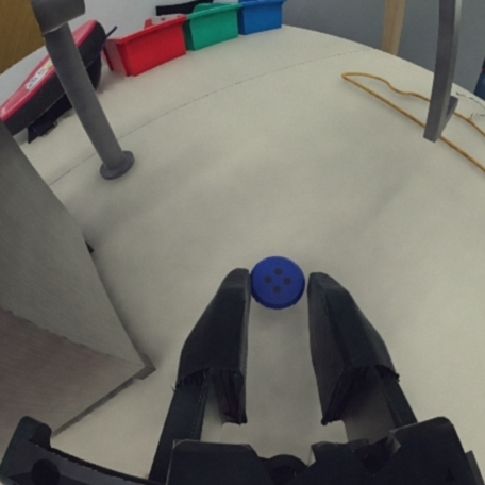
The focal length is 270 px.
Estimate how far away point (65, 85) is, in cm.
12.4
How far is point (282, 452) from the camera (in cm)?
9.3
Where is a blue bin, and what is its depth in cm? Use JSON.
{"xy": [266, 16], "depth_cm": 41.1}
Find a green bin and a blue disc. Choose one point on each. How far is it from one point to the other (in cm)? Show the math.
Green bin: pixel (197, 27), depth: about 34.6 cm
Blue disc: pixel (272, 273), depth: about 10.1 cm
Difference in the image plane: about 39.8 cm
Depth difference = 34.6 - 10.1 = 24.5 cm
Distance = sqrt(difference in the image plane^2 + depth difference^2) = sqrt(39.8^2 + 24.5^2) = 46.7 cm
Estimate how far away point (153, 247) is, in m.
0.157
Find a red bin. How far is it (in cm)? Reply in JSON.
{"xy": [128, 59], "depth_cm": 31.0}
